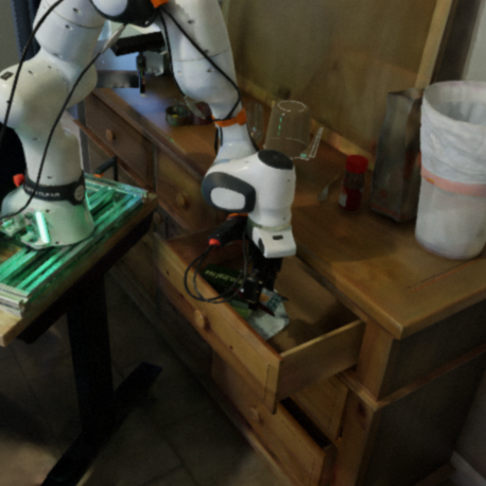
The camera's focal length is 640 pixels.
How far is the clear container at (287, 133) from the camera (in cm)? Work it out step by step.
True span ≈ 14.3 cm
Opposite edges: (268, 124), (320, 135)
Span in pixels = sqrt((320 - 268)^2 + (135 - 124)^2) = 53 px
Distance from the camera = focal length * true span / span in pixels = 640 * 14.3 / 53 = 172.7 cm
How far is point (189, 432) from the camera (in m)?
2.051
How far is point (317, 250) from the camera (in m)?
1.384
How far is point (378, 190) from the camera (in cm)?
150.3
